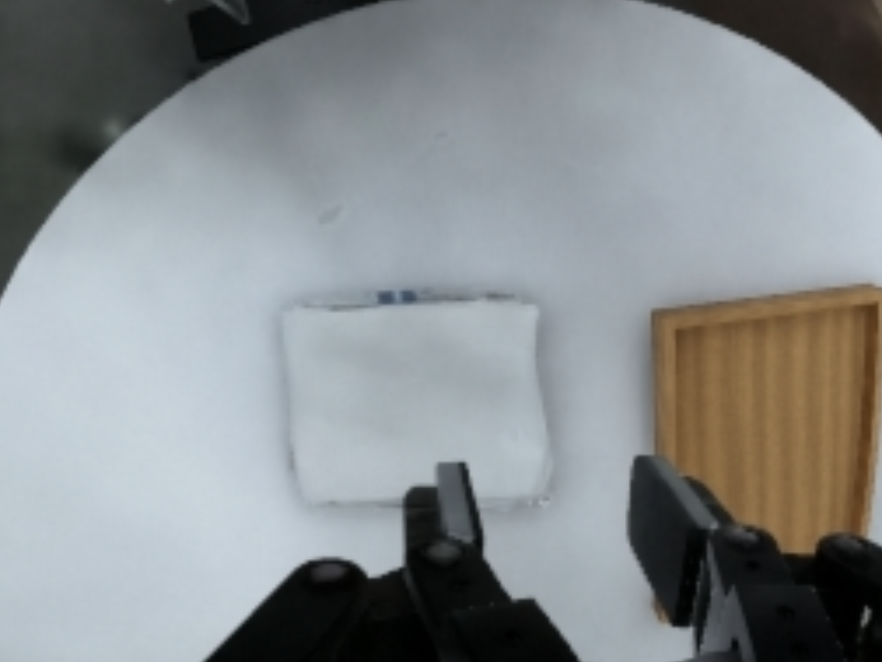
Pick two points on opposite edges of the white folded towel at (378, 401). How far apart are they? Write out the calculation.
Actual size ≈ 16.7 cm
Edge pixels: (287, 401), (542, 401)
Size in pixels = 542 - 287 = 255 px
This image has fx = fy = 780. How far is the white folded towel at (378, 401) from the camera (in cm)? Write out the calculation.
Distance = focal length · actual size / size in pixels = 780 · 16.7 / 255 = 51.1 cm
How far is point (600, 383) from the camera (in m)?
0.518
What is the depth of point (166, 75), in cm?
116.3
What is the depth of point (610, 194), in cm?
48.5
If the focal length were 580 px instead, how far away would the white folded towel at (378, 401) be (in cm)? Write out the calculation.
Distance = focal length · actual size / size in pixels = 580 · 16.7 / 255 = 38.0 cm
